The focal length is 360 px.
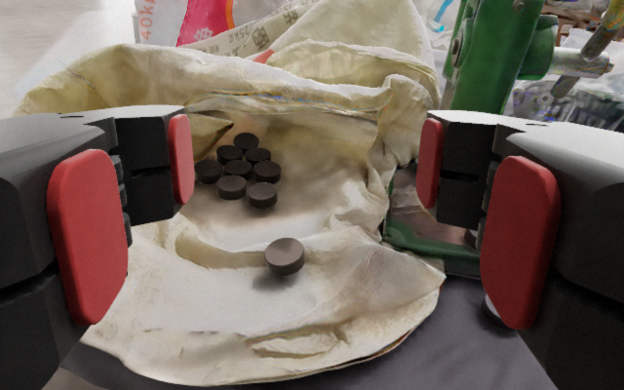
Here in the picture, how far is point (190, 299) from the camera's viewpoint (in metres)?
0.282

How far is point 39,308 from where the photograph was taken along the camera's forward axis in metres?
0.060

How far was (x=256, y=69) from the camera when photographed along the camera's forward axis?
1.180 feet

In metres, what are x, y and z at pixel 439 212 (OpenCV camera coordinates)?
(0.048, 0.006, 0.136)

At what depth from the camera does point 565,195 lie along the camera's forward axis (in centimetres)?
6.3

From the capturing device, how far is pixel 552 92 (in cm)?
34.6

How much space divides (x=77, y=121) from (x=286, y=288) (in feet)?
0.750

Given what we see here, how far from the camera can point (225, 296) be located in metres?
0.288

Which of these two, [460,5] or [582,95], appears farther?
[582,95]

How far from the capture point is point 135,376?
30.0 cm

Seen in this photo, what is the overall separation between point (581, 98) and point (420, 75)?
10.87 inches

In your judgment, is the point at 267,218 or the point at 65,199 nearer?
the point at 65,199

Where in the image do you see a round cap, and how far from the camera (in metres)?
(292, 259), 0.293 metres

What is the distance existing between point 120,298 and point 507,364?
0.296 metres

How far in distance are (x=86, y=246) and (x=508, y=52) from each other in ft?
1.013

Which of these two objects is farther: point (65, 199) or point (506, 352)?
point (506, 352)

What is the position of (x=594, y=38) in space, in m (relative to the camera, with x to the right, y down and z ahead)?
(0.227, -0.126, 0.292)

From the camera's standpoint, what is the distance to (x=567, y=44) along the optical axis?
60.9 cm
